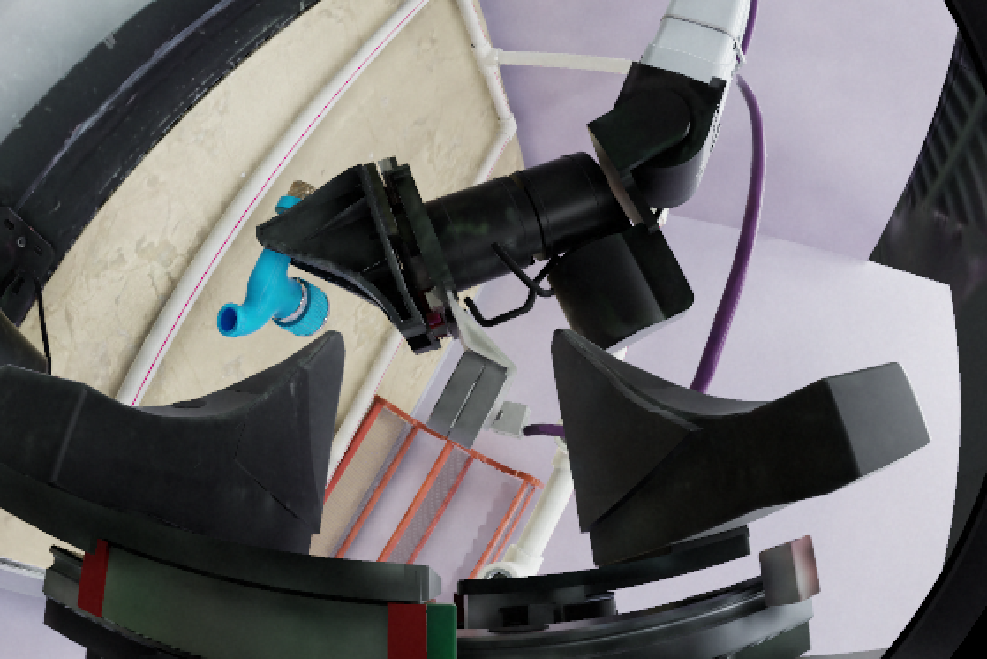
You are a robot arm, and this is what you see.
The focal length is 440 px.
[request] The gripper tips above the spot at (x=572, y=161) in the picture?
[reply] No.
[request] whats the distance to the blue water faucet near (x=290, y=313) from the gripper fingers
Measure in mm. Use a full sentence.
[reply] Right now, the blue water faucet near (x=290, y=313) is 165 mm from the gripper tips.
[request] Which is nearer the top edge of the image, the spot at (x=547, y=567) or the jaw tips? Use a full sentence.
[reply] The jaw tips are closer to the top edge than the spot at (x=547, y=567).
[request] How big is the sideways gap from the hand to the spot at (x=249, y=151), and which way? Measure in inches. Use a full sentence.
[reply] Centering the tool tip on the spot at (x=249, y=151) calls for a sideways translation of 8.5 in left.
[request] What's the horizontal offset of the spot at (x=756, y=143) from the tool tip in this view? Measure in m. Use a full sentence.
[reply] To line the gripper up with the spot at (x=756, y=143), it needs to move 0.131 m right.
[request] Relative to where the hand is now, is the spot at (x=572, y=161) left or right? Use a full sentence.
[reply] Relative to the end effector, the spot at (x=572, y=161) falls on the right.
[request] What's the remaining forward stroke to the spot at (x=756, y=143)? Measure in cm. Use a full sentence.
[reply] For the fingertips to be even with the spot at (x=756, y=143), the arm must advance 5.8 cm.
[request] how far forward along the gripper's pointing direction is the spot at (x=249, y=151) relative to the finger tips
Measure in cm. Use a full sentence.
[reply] In the gripper's forward direction, the gap from the tips to the spot at (x=249, y=151) measures 30.9 cm.
